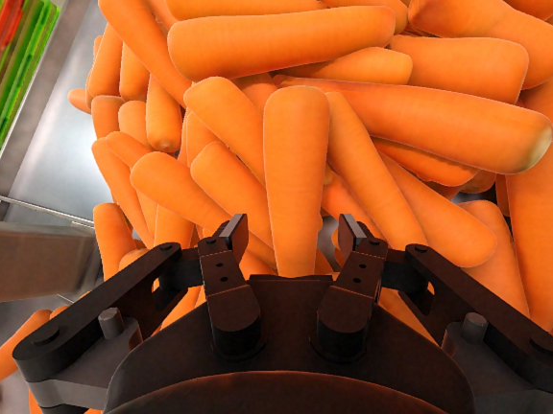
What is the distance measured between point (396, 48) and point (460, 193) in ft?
0.531

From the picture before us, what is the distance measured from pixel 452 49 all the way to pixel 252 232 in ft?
0.697

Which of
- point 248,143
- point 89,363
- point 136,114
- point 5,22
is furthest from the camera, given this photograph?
point 5,22

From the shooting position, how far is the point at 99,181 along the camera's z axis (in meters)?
0.482

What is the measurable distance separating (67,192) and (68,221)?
0.220 feet

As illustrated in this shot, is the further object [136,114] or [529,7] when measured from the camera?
[136,114]

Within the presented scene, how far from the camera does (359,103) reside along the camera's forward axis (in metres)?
0.173

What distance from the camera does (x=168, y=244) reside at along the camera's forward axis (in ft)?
0.352

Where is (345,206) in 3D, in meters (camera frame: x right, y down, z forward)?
(0.065, -0.001, 0.211)

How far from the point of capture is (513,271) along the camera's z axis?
18.4cm

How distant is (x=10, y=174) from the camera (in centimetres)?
60.2

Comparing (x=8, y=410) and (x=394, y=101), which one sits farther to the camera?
(x=8, y=410)

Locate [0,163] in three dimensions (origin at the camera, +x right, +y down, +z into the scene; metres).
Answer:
(-0.636, -0.102, 0.583)

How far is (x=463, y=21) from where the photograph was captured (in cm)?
16.2

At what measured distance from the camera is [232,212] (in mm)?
209

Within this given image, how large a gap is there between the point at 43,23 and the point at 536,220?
1046mm

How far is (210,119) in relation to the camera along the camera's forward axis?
0.601ft

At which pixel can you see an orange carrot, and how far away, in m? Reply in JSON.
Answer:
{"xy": [512, 143], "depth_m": 0.130}
